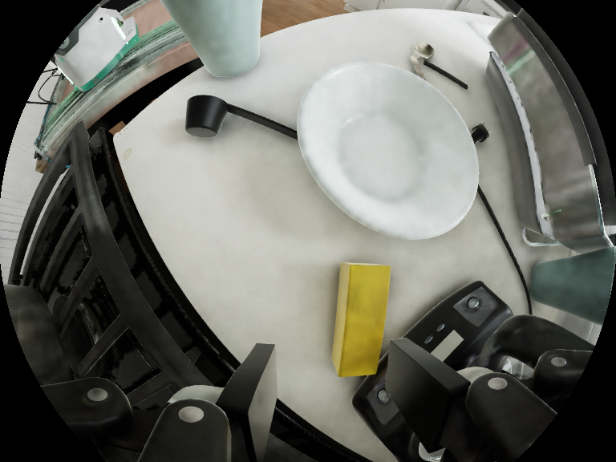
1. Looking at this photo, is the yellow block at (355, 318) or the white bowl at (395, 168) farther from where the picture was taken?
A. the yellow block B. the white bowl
B
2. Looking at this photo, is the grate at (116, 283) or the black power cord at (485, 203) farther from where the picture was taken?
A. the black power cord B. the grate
A
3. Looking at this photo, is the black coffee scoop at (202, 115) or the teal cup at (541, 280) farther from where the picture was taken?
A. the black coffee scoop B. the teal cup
B
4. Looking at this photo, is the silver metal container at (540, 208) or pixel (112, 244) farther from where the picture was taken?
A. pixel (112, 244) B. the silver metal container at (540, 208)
B
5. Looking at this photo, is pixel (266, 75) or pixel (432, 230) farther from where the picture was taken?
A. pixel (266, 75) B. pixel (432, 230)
A
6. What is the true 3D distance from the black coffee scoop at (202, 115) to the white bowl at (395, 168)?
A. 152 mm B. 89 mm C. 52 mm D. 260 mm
A
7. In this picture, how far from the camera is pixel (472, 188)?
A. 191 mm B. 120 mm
B
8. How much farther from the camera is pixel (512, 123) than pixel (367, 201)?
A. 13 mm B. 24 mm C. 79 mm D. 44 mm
B
